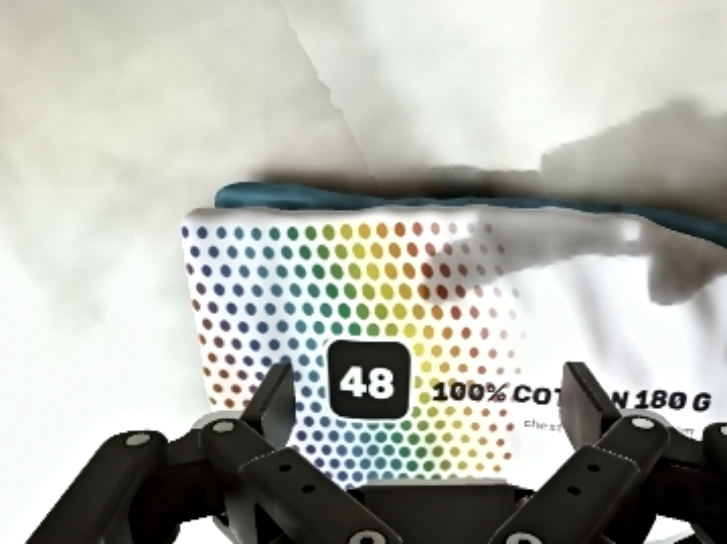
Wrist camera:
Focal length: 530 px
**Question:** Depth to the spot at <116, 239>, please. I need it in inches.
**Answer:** about 10.5 inches

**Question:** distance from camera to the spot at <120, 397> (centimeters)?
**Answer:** about 28.4 centimeters

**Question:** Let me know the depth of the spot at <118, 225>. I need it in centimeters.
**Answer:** about 26.5 centimeters

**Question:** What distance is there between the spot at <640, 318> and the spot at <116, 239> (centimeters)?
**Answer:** about 24.5 centimeters

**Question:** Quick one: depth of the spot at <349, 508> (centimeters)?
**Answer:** about 9.1 centimeters

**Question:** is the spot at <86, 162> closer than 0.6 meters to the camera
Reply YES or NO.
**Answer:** YES

